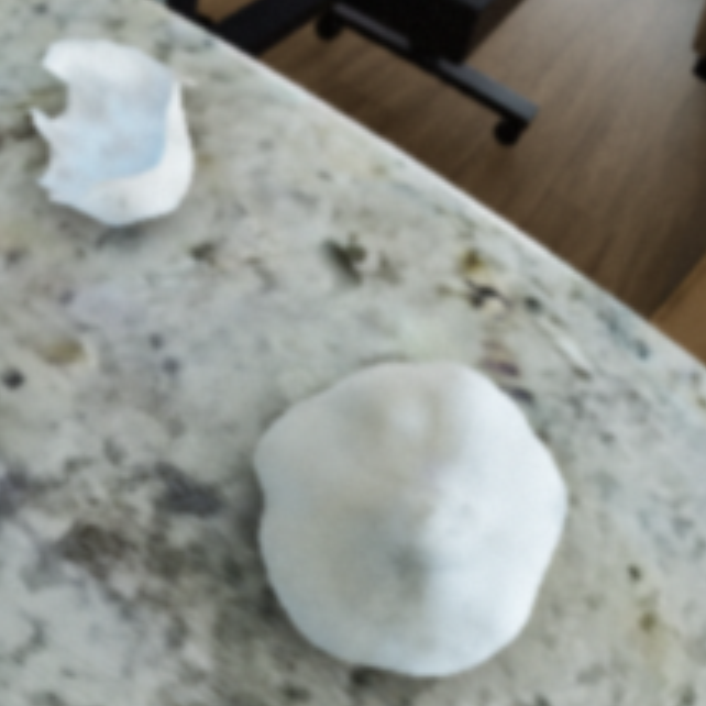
Prompt: Distance of the white garlic skin seen at [117, 143] relative to the spot at pixel [453, 232]? No need to be exact. Don't use digits.
Response: four inches

Prompt: Distance of the spot at pixel [677, 410] relative to the spot at pixel [486, 542]? No need to be exact. Don't use digits.
Response: four inches

Prompt: Distance of the spot at pixel [608, 677] relative to the spot at pixel [602, 489]? No need to be exact. Don't use digits.
Response: two inches

Prompt: Distance of the spot at pixel [374, 496] relative to the spot at pixel [31, 186]? No need to be exact. Don't use digits.
Response: five inches

Prompt: Give me the depth of the spot at pixel [453, 232]. No need to be exact. Don't use digits.
Response: eight inches

Prompt: Work out how far the spot at pixel [486, 542] is from the camera's viewpoint. No need to be exact. Don't use digits.
Response: five inches

Prompt: I need to know: is the white garlic skin seen at [117, 143] over 20 inches from the camera? Reply YES or NO.
Response: NO

Prompt: Estimate the distance from the camera to the spot at pixel [602, 489]. No need to be exact. Don't use digits.
Response: seven inches

